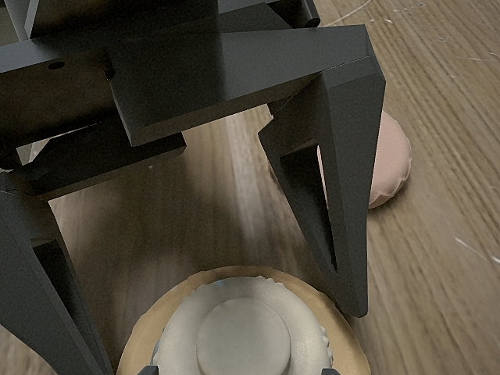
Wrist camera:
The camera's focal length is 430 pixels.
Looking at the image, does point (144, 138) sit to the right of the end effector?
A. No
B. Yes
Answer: A
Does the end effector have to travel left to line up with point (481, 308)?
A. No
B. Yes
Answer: A
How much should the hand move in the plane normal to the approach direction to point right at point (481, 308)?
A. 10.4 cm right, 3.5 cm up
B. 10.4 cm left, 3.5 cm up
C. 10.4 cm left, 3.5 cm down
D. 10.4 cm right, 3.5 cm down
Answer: D
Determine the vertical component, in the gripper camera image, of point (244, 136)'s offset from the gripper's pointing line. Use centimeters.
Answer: 1.9 cm up
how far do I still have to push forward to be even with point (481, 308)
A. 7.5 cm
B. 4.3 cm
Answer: A
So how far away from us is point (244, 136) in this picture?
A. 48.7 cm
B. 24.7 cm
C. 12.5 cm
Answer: B
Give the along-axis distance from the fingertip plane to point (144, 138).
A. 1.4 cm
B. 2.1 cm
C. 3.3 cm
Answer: C
